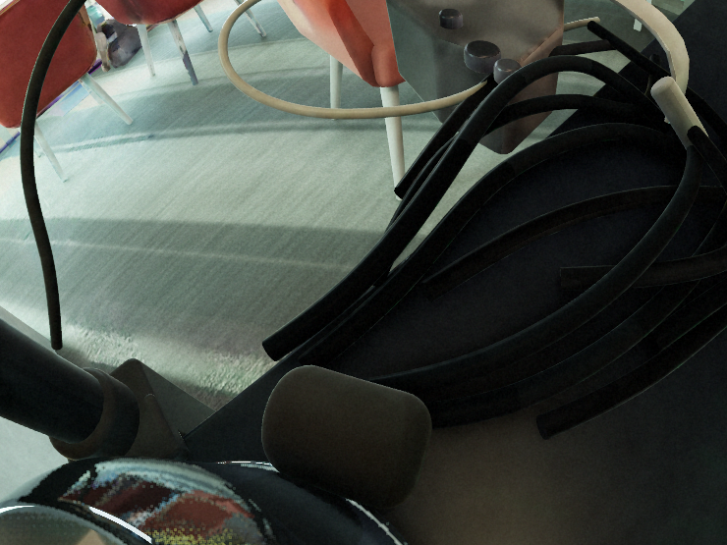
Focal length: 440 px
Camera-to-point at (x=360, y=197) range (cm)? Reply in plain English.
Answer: I'd say 117.6 cm.
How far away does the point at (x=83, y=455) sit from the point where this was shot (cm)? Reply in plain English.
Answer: It's roughly 8.1 cm from the lens.
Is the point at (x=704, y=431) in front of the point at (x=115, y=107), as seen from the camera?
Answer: Yep
